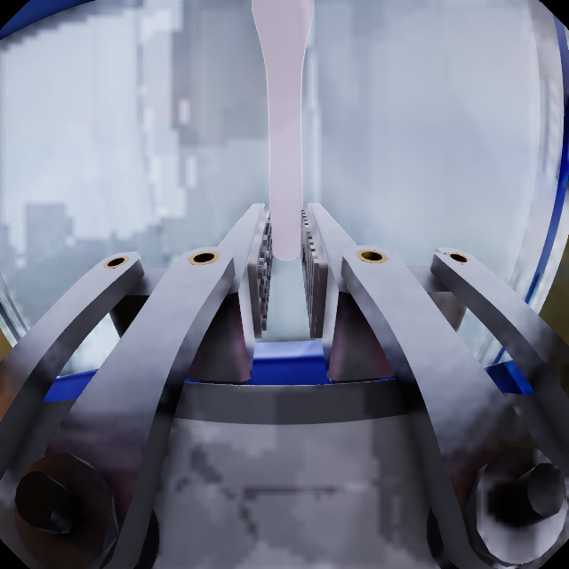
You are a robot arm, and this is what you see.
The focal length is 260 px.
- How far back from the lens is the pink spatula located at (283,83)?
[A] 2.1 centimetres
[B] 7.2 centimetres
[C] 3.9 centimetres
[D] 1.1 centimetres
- B
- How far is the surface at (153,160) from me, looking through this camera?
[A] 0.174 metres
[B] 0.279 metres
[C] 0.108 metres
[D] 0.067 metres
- C
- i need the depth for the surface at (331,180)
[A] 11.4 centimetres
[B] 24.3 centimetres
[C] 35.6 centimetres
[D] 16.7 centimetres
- A
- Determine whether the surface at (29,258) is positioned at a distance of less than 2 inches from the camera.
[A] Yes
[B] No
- B
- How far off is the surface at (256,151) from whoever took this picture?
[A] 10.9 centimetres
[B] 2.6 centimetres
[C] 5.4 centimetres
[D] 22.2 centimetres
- A
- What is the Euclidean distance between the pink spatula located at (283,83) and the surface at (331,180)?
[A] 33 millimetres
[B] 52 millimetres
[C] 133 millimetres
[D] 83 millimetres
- B
